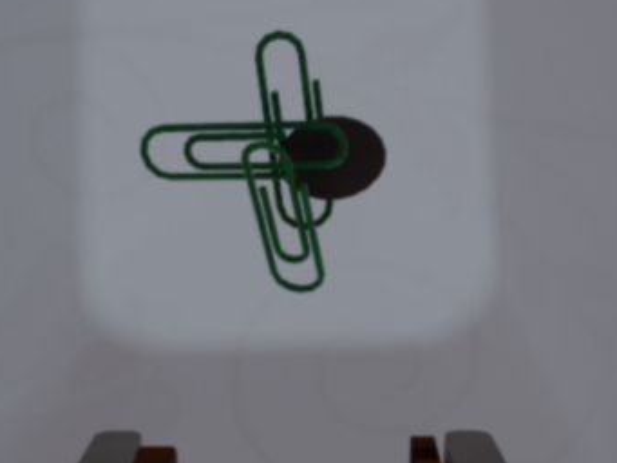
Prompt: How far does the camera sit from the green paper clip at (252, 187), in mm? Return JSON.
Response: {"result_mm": 134}

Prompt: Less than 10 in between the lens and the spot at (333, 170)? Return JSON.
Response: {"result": true}

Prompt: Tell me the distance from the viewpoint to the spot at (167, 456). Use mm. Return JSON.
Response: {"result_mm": 84}

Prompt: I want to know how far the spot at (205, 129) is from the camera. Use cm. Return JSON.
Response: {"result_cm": 13.5}

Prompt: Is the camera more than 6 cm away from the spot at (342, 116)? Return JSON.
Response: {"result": true}

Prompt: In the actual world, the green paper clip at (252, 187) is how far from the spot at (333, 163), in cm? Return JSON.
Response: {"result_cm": 1.1}

